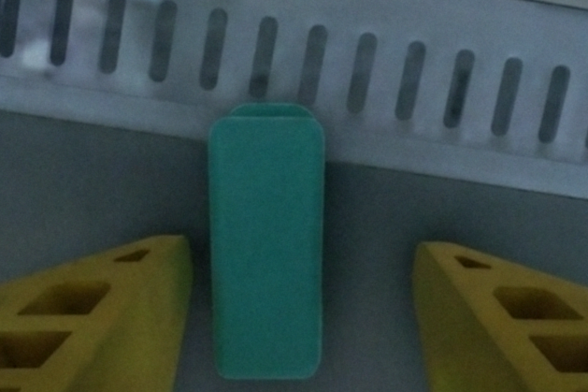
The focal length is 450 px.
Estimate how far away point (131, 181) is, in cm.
9.9
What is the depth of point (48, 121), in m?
0.10
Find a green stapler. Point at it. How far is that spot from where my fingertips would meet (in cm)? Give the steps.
Where the fingertips would meet: pixel (303, 256), depth ≈ 9.7 cm
Green stapler: pixel (260, 193), depth ≈ 7.6 cm
Forward = object depth - fingertip depth = 7.6 - 9.7 = -2.1 cm
Right of the fingertips ≈ -0.7 cm
Down from the fingertips ≈ -1.6 cm
Total distance = √(forward² + right² + down²) = √((-2.1)² + (-0.7)² + (-1.6)²) = 2.7 cm
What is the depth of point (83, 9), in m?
0.10
